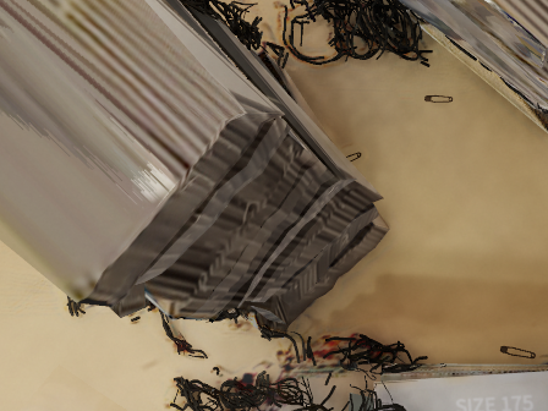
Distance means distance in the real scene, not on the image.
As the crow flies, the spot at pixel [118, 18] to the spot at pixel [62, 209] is 7.0 cm.
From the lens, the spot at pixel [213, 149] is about 38.1 cm away.
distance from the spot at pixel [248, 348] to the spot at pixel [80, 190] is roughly 29.4 cm
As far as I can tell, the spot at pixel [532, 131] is 65.0 cm from the camera.
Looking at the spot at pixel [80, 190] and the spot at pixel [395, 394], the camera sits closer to the spot at pixel [80, 190].
